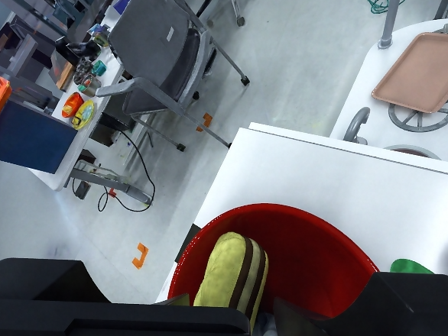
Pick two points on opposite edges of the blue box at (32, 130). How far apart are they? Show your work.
Actual span ≈ 27.0 cm
Opposite edges: (17, 164), (41, 111)
Apparent span = √((41 - 17)² + (164 - 111)²) = 58 px
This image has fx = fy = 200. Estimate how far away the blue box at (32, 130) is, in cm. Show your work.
Distance from the camera = focal length × actual span / apparent span = 200 × 27.0 / 58 = 93.1 cm
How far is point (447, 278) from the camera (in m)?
0.045
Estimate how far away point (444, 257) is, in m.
0.131
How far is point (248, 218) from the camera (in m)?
0.158
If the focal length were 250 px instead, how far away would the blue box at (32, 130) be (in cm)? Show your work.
Distance from the camera = focal length × actual span / apparent span = 250 × 27.0 / 58 = 116.4 cm
